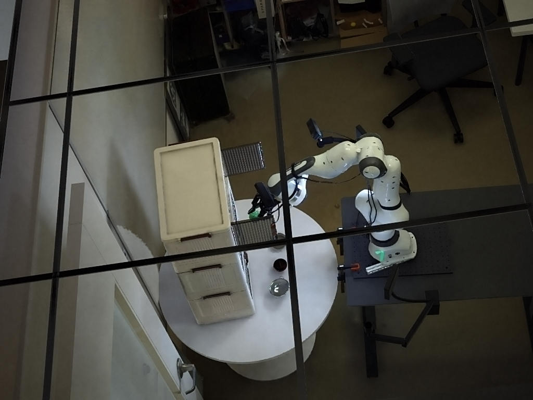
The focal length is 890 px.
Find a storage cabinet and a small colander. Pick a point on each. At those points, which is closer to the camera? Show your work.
Storage cabinet: pixel (192, 279), depth: about 394.9 cm
Small colander: pixel (276, 290), depth: about 435.4 cm
Comparison: 394.9 < 435.4
Closer to the camera: storage cabinet
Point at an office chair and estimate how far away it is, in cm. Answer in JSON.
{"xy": [424, 59], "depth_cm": 527.3}
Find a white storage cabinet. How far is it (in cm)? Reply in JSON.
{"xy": [222, 302], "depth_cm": 417.2}
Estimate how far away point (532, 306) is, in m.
4.75
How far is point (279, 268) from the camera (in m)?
4.39
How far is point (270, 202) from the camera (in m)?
3.87
